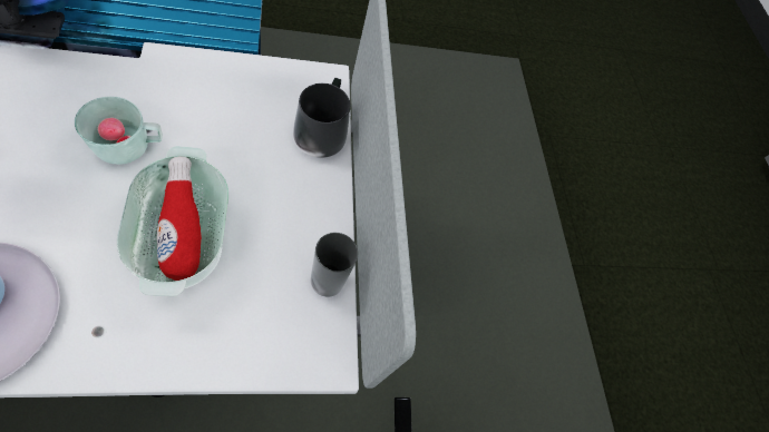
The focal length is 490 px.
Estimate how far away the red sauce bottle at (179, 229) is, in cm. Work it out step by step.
Physical size ≈ 23.1 cm
Endpoints: (179, 156), (179, 278)
Apparent size = 278 - 156 = 122 px
Distance = focal length * physical size / apparent size = 490 * 23.1 / 122 = 92.8 cm
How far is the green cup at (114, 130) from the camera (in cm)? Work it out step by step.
Physical size ≈ 12.7 cm
Endpoints: (93, 152), (138, 107)
Apparent size = sqrt((138 - 93)^2 + (152 - 107)^2) = 64 px
Distance = focal length * physical size / apparent size = 490 * 12.7 / 64 = 97.2 cm
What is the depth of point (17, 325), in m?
0.839
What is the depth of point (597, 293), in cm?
180.0
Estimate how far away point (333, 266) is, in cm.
100.4
